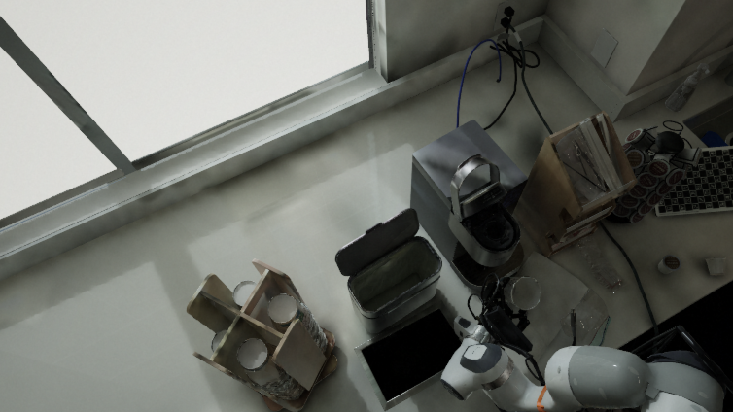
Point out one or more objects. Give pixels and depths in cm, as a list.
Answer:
- clear plastic bag (597,266): 145.6 cm
- white patterned paper cup (528,288): 137.6 cm
- bin (400,257): 134.8 cm
- wooden organizer (537,212): 141.6 cm

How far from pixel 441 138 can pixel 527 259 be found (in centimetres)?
46.9

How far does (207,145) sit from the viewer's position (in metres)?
1.618

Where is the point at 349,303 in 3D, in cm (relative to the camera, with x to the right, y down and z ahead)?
(-4.9, 28.4, 146.0)

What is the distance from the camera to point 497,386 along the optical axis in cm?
111.6

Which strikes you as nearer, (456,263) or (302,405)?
(302,405)

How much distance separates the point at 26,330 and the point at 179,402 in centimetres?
53.3

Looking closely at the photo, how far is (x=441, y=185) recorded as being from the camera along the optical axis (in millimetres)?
1251

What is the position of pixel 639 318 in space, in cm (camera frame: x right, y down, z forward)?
(75.7, 31.2, 139.5)

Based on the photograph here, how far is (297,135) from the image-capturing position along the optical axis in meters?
1.657

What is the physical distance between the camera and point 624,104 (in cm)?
160.1

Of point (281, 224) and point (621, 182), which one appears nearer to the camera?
point (621, 182)

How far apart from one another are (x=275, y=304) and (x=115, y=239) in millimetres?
830

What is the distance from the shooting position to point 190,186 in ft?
5.279

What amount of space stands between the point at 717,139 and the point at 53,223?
2.257 m

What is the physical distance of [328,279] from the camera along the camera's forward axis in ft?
4.911

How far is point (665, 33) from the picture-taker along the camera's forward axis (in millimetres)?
1376
